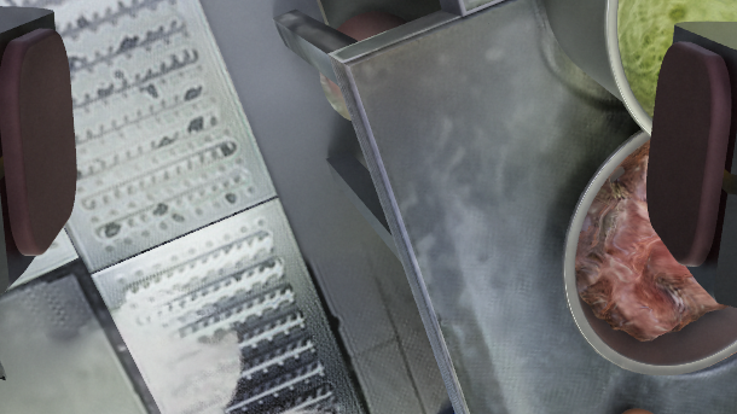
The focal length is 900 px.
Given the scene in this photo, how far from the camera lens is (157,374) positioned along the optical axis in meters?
1.380

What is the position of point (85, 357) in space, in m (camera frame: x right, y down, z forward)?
(-0.424, 0.226, 1.347)

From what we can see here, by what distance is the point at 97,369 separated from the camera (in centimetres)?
135.7

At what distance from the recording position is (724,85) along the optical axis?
4.56 inches

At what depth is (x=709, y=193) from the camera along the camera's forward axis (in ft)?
0.387

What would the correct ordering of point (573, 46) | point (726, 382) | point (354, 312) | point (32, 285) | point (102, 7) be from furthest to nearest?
1. point (354, 312)
2. point (32, 285)
3. point (102, 7)
4. point (726, 382)
5. point (573, 46)

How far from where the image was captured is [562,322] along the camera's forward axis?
1.944ft

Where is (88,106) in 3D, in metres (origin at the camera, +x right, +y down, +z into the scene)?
(-0.385, -0.138, 1.236)

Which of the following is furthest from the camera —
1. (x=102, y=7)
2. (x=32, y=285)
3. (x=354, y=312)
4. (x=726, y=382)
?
(x=354, y=312)

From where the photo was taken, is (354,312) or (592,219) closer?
(592,219)

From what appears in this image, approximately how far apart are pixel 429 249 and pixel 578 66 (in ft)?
0.466

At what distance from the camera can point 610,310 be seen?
57.6 cm

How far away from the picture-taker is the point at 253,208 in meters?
1.338

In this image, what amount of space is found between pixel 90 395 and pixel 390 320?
47.9cm

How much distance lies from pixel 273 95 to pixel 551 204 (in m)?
0.793

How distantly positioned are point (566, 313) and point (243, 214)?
2.666 feet

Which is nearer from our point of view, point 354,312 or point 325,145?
point 325,145

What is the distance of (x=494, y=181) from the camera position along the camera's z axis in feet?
1.802

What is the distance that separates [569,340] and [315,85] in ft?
2.586

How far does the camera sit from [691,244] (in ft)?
0.399

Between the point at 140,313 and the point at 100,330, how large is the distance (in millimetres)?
63

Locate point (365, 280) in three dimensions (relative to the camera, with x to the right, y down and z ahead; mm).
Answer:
(-5, 117, 1424)

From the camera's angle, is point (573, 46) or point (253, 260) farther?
point (253, 260)
